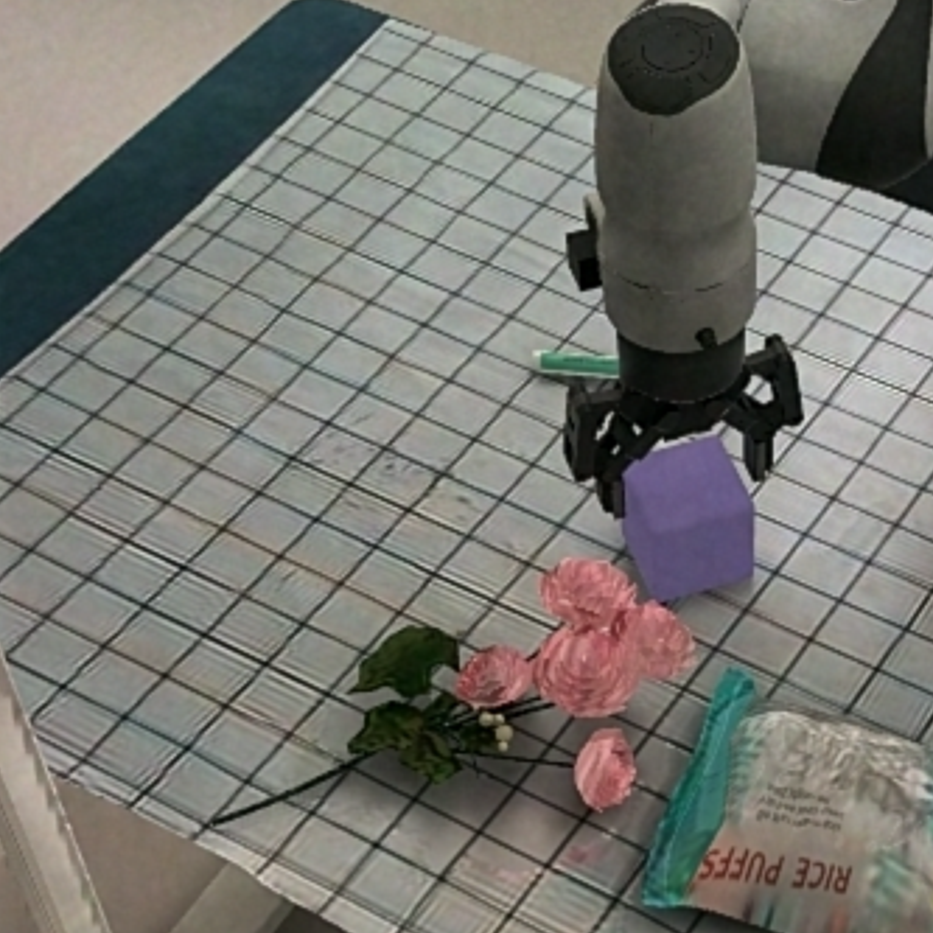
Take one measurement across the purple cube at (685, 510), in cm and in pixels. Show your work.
Actual span ≈ 9.5 cm
Endpoints: (667, 445), (708, 588)
Span in pixels = sqrt((708 - 667)^2 + (588 - 445)^2) = 149 px
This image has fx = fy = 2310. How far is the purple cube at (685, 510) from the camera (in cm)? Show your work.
Distance from the camera = focal length * actual span / span in pixels = 2310 * 9.5 / 149 = 147.3 cm
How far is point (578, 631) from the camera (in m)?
1.362
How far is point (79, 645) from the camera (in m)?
1.461
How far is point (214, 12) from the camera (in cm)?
299.6
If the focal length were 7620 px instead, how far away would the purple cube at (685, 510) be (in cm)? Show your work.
Distance from the camera = focal length * actual span / span in pixels = 7620 * 9.5 / 149 = 485.8 cm
